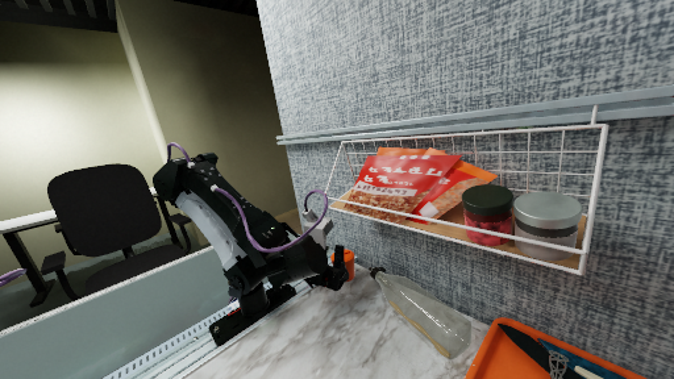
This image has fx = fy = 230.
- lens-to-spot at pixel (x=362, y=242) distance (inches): 27
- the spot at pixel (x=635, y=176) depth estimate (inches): 11
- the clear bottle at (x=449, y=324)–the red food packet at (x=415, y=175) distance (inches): 10
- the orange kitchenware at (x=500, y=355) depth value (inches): 15
